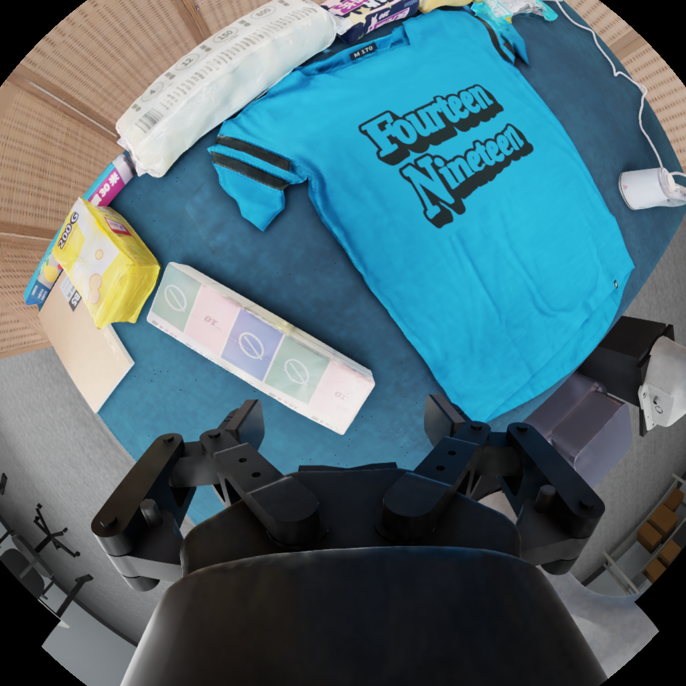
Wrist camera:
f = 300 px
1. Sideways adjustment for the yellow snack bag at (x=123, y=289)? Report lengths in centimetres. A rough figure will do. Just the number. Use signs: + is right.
-26
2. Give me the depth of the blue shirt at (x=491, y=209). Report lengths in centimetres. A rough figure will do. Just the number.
32
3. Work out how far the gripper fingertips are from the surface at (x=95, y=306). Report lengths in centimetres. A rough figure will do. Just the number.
33
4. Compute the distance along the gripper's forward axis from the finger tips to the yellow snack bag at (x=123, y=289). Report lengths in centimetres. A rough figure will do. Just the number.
14
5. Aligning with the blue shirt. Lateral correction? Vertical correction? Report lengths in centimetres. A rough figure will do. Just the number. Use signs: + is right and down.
[+20, -17]
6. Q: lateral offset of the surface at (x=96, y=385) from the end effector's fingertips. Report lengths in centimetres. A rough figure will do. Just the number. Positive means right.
-39
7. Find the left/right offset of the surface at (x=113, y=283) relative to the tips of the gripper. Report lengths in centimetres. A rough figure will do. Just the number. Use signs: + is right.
-26
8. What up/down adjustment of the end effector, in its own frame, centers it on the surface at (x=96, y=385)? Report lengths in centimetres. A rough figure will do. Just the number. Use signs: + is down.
+7
